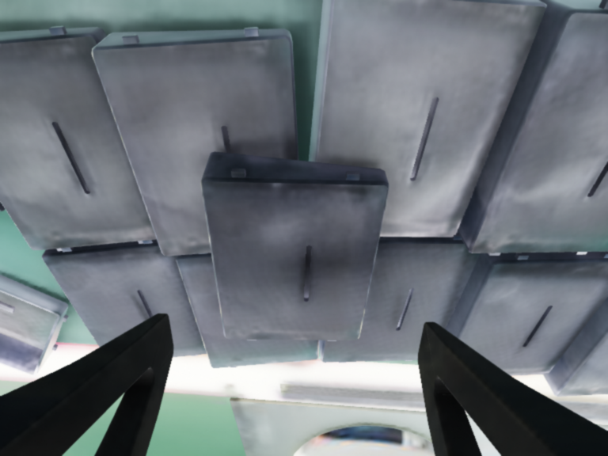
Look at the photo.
The range from the camera to the dark rectangular plastic case located at x=271, y=263 is 13.9 cm.
Going straight from the dark rectangular plastic case located at x=271, y=263 to the spot at x=172, y=86 covers 6.3 cm.
The camera sees the spot at x=389, y=121 at a depth of 11.9 cm.
Of the spot at x=408, y=203 and the spot at x=172, y=86, the one farther from the camera is the spot at x=408, y=203.
The spot at x=552, y=385 is at a depth of 19.6 cm.
From the viewpoint of this photo, the spot at x=380, y=163 is 12.8 cm away.
The depth of the spot at x=560, y=315 is 16.9 cm.
